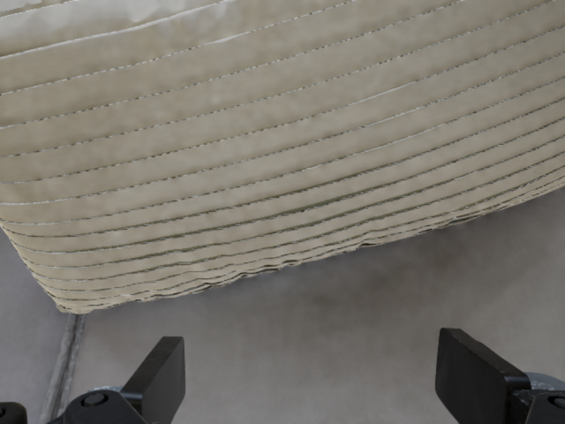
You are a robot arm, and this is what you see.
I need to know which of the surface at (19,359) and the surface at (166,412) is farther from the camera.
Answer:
The surface at (19,359).
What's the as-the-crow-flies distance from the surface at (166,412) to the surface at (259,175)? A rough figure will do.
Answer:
10 centimetres.
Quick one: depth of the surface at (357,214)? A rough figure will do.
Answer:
20 centimetres.
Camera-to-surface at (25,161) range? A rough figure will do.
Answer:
16 centimetres.
